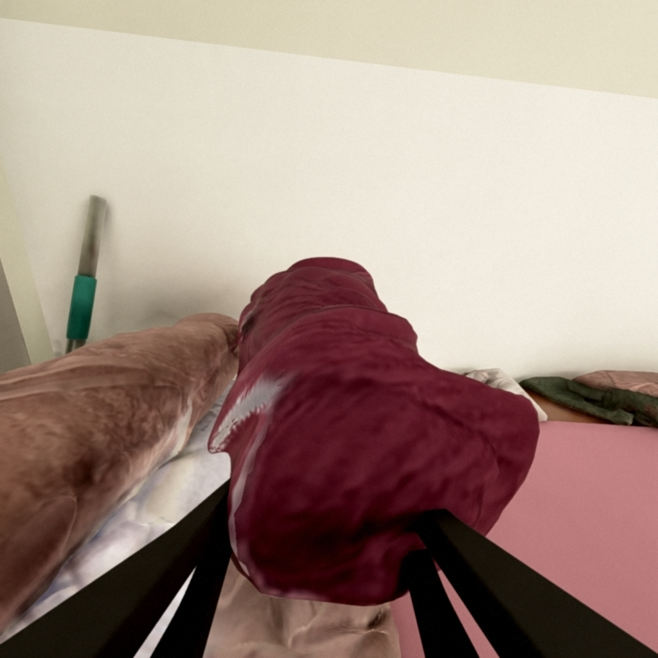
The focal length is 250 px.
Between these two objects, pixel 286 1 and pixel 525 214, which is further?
pixel 525 214

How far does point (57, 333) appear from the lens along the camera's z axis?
47.8 centimetres

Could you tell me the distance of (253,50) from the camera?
1.314ft

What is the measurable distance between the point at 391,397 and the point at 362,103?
55.0 cm

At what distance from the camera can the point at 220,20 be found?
387 millimetres

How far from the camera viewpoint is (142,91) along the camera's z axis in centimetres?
39.9

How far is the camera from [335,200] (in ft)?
1.54

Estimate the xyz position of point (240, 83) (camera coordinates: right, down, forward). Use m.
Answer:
(-0.146, -0.405, 0.409)

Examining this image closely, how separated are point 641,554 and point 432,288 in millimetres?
431

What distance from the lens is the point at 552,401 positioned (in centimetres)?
52.5

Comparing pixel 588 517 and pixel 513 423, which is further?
pixel 588 517

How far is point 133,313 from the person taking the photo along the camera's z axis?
0.48m

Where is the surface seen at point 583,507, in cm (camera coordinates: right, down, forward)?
(29.0, 20.3, 28.3)

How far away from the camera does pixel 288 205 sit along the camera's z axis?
0.46 metres

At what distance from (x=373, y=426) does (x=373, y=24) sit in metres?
0.63

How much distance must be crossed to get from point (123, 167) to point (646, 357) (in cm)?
124.1

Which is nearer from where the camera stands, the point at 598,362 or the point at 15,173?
the point at 15,173
